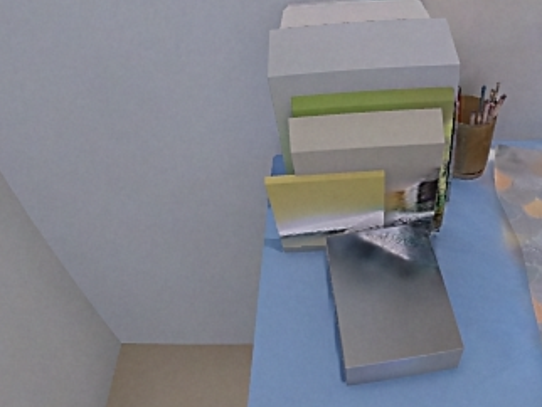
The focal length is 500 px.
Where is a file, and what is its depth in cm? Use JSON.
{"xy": [349, 7], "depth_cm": 65.0}
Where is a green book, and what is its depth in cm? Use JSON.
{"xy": [366, 98], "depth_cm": 57.8}
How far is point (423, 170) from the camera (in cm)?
62.0
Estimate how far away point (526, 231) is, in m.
0.74
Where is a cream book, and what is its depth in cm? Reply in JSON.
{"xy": [334, 152], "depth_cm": 59.8}
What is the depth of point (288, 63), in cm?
57.4
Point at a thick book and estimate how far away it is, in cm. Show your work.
Position in the image: (403, 283)
Edge pixels: (335, 312), (447, 294)
Span in the image = sqrt((447 - 335)**2 + (312 - 294)**2) = 113 px
Actual span ~ 15.0 cm
Depth = focal length * actual span / span in the image = 500 * 15.0 / 113 = 66.4 cm
